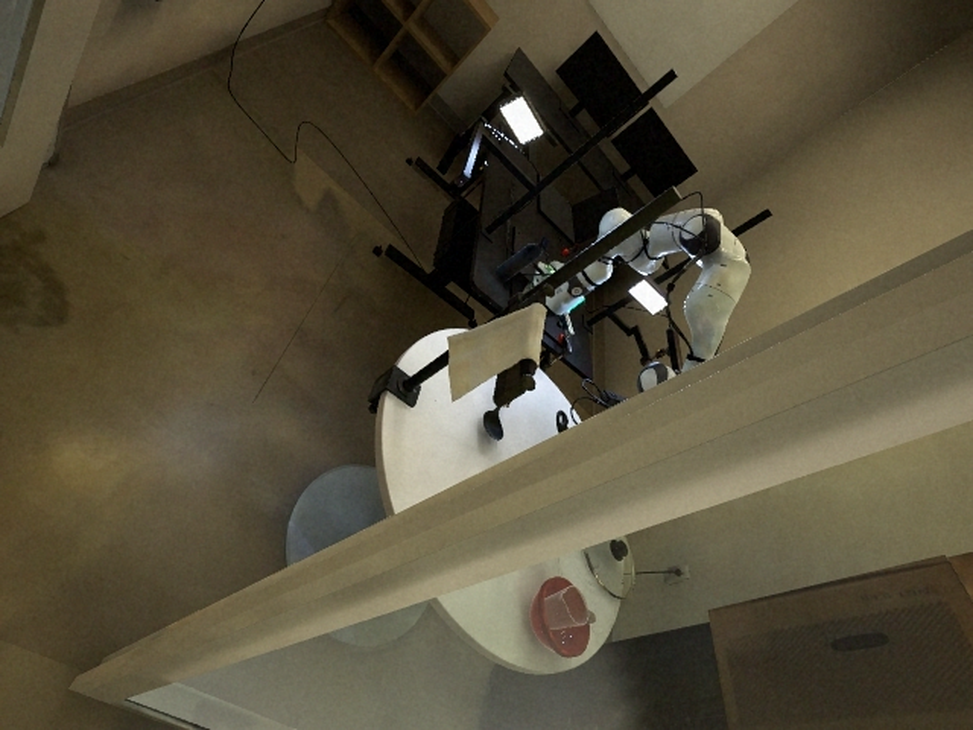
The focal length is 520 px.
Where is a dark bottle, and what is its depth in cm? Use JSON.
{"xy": [505, 269], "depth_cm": 169.3}
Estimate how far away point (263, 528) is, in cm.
158.2
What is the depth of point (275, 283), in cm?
206.3
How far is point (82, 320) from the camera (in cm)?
149.1
